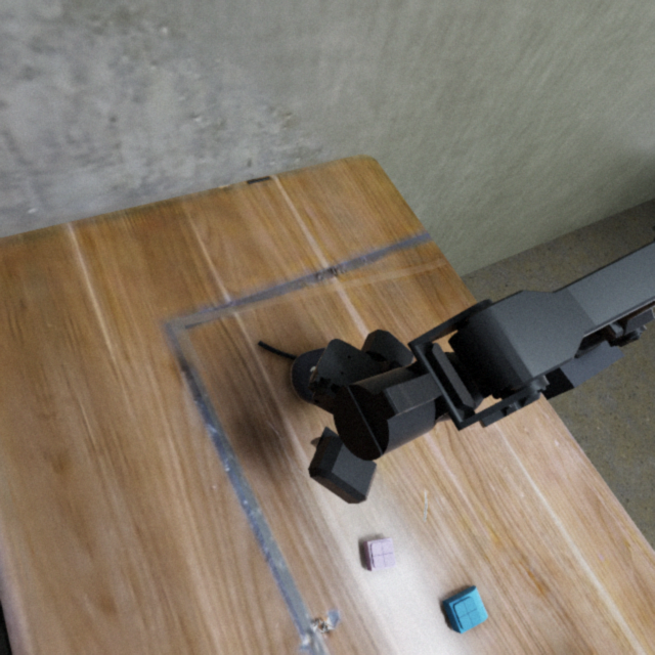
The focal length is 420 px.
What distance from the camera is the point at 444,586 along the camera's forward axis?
517mm

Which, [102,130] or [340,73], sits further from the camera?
[340,73]

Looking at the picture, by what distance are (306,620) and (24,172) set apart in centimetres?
65.3

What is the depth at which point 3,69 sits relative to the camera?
440mm

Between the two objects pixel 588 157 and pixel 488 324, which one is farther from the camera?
pixel 588 157

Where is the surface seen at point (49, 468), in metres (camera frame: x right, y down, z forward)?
(-0.325, 0.165, 0.488)

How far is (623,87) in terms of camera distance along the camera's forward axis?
113.0cm

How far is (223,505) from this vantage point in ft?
1.665

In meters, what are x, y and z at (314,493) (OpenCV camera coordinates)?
(-0.016, 0.213, 0.534)

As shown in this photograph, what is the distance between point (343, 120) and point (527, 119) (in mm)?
570

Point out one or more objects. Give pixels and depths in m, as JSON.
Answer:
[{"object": "blue toy building block", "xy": [457, 611], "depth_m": 0.486}, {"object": "purple toy building block", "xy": [377, 549], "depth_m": 0.498}]

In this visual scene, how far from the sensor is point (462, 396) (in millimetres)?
308

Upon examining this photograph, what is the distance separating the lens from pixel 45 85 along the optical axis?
1.545 ft

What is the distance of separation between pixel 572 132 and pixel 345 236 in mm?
925

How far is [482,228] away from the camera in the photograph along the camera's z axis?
1.514 m

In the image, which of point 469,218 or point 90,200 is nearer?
point 90,200

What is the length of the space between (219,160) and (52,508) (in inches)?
21.10

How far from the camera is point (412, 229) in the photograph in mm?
772
